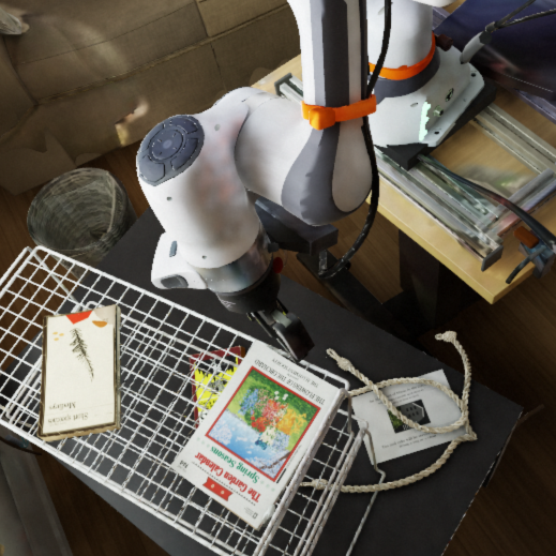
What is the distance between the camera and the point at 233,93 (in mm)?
657

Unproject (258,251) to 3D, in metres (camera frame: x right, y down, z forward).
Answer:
(-0.019, -0.027, 0.682)

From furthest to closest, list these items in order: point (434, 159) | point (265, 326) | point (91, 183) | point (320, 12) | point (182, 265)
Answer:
point (91, 183) → point (434, 159) → point (265, 326) → point (182, 265) → point (320, 12)

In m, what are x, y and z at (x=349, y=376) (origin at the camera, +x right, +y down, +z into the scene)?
(0.133, 0.183, 1.261)

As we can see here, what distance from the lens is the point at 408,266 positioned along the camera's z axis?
5.205 ft

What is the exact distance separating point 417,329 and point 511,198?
0.70 metres

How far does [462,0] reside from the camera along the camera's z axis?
128.9 cm

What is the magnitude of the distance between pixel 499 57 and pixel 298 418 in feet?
2.32

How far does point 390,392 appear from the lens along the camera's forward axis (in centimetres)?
123.1

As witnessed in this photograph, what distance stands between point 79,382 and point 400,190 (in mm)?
575

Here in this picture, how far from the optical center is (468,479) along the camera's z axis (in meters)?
1.14

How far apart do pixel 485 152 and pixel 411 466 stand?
54.5 centimetres

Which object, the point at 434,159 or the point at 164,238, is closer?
the point at 164,238

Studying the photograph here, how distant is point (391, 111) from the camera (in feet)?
3.36

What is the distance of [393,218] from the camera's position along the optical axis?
109.9cm

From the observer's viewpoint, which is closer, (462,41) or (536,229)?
(536,229)

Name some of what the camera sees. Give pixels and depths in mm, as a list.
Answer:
- white book [79, 359]: 927 mm
- white wire shelf [266, 520]: 786 mm
- beige rope [378, 487]: 1146 mm

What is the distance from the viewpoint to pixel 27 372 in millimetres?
1381
